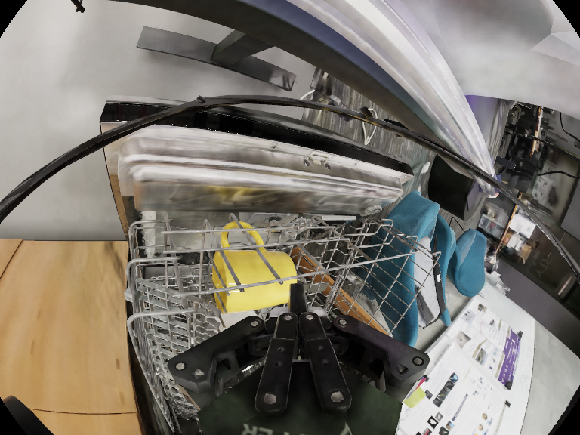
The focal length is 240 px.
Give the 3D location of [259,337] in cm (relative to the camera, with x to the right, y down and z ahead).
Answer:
(-1.7, 6.5, 11.6)

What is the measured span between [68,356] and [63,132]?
69.5 cm

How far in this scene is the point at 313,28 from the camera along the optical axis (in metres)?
0.077

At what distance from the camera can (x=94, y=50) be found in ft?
1.425

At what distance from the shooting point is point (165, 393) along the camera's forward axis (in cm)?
29.9

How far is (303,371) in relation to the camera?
90 mm

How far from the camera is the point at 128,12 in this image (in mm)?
426

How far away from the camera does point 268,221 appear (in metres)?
0.472

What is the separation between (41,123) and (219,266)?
0.845 m

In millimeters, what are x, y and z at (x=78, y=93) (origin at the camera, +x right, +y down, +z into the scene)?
(-699, -410, 471)

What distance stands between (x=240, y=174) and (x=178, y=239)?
14.84 inches

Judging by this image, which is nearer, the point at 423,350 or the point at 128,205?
the point at 128,205

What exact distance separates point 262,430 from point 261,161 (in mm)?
274

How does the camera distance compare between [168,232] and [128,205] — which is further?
[128,205]

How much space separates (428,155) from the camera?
1631mm

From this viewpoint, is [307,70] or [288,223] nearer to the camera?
[288,223]

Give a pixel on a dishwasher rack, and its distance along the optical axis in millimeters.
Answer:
[137,294], 193 millimeters

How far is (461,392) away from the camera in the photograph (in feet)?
3.401
